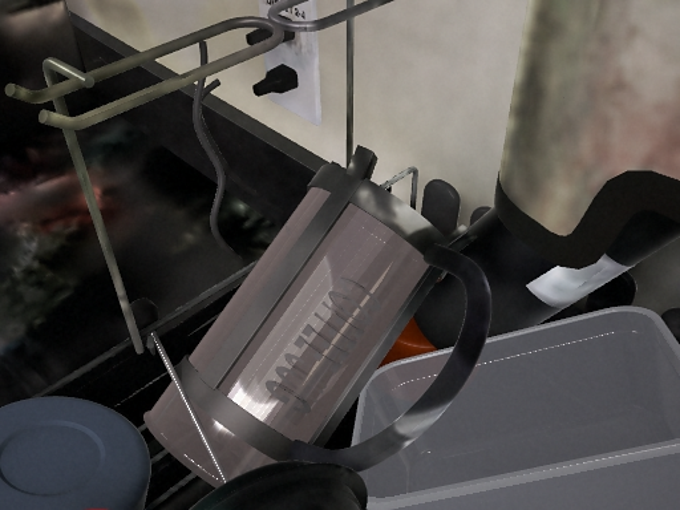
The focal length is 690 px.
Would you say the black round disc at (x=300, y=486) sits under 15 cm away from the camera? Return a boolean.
false
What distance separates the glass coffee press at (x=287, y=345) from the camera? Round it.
I'd estimate 36 cm.
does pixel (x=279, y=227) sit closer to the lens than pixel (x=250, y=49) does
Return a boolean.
false
